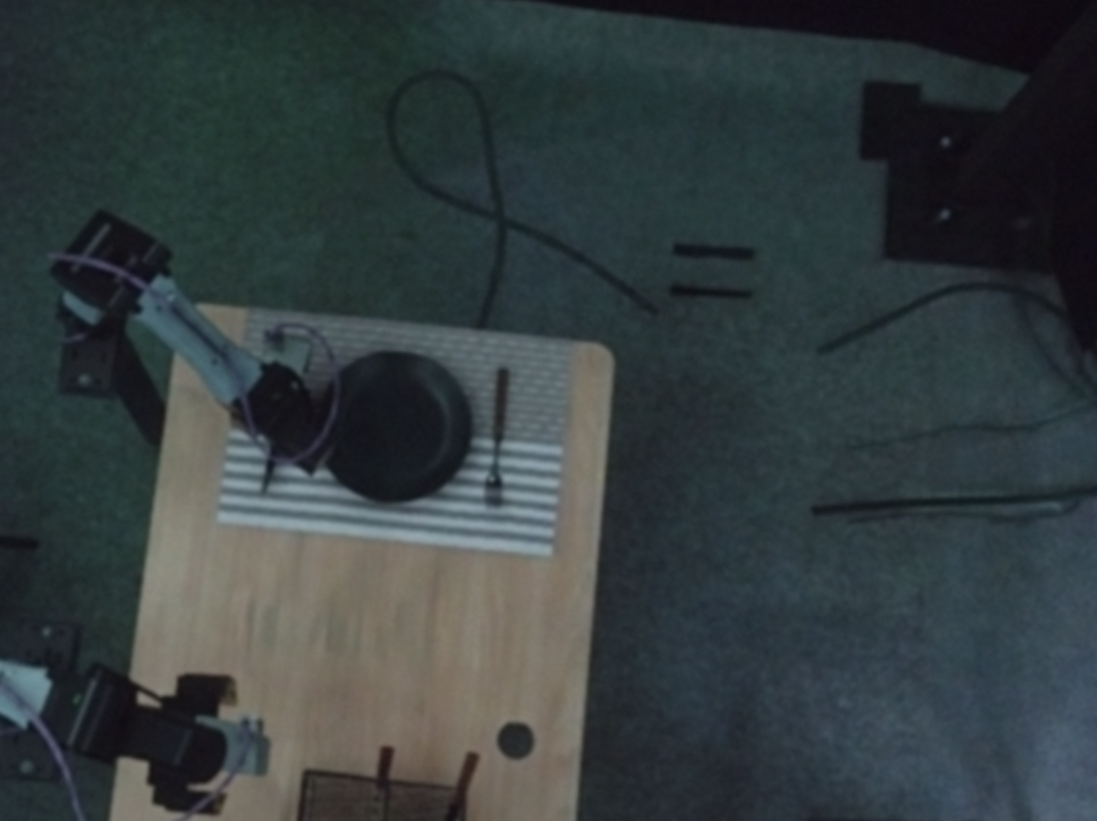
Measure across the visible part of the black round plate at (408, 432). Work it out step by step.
Actual size ≈ 20.8 cm
Edges: (386, 502), (416, 354)
Size in pixels = √((416 − 386)² + (502 − 354)²) = 151 px
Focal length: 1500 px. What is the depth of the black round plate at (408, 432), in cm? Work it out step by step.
Distance = focal length × actual size / size in pixels = 1500 × 20.8 / 151 = 206.6 cm
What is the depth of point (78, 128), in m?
2.776
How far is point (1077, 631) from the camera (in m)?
2.579
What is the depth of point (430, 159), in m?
2.756
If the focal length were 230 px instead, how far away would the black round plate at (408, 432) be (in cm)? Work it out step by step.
Distance = focal length × actual size / size in pixels = 230 × 20.8 / 151 = 31.7 cm
